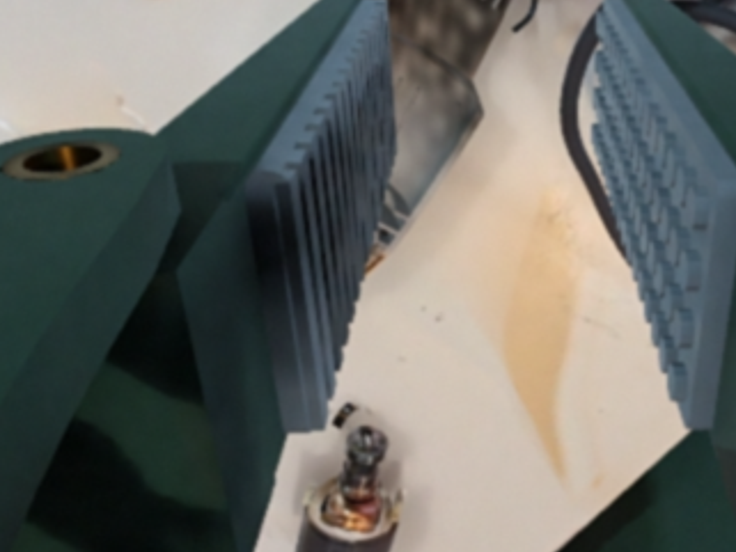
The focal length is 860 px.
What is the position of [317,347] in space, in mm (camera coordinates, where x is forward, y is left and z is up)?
(69, 4, -6)

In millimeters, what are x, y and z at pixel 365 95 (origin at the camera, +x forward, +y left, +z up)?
(97, 0, 20)

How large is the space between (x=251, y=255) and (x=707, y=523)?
75.4cm

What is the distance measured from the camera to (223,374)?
0.183ft

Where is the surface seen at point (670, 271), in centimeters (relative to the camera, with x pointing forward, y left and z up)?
(7.0, -2.6, 0.0)

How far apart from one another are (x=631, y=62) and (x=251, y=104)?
0.138 ft

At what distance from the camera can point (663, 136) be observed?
69mm

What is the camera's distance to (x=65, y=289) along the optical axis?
0.122 feet

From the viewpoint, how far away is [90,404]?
52 mm

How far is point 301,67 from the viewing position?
0.084 meters

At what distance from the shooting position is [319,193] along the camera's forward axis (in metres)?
0.071

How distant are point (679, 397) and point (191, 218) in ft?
0.129

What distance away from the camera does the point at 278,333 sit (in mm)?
66

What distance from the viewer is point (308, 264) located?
0.066 metres

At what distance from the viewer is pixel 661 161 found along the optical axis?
70 mm

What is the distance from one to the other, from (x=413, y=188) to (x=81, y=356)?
0.269m
